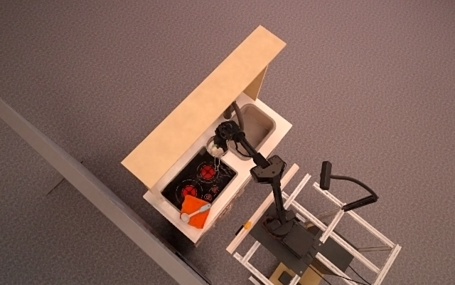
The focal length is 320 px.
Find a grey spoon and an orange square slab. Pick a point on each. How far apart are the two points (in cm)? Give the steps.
Grey spoon: at (205, 207), depth: about 128.1 cm
Orange square slab: at (194, 204), depth: about 128.9 cm
Difference across the image: about 4.4 cm
Depth difference = 128.9 - 128.1 = 0.8 cm
Straight-line distance = sqrt(difference across the image^2 + depth difference^2) = sqrt(4.4^2 + 0.8^2) = 4.5 cm
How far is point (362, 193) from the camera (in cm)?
203.6
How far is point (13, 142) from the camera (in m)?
1.980
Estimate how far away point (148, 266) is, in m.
1.800
